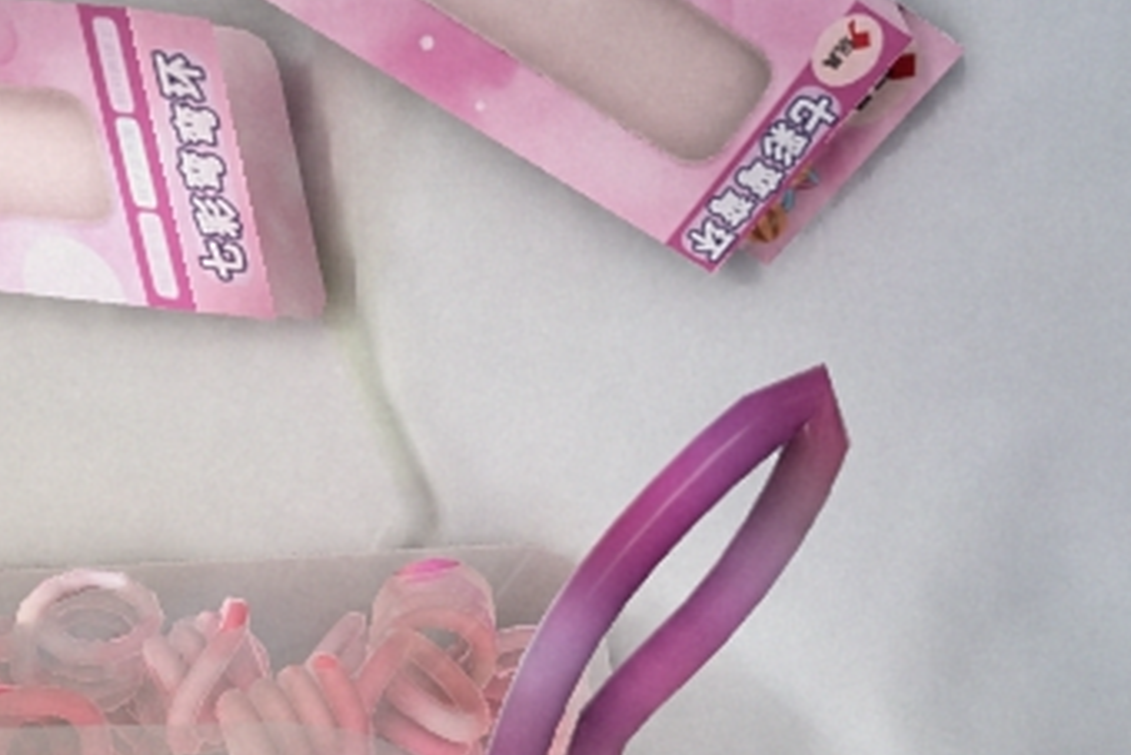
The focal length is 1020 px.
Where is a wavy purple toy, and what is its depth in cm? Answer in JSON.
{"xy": [710, 610], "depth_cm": 10.9}
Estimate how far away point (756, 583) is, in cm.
10.8
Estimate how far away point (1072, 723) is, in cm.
30.2
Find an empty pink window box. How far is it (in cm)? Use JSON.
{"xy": [48, 104], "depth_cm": 26.4}
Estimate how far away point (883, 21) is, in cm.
22.3
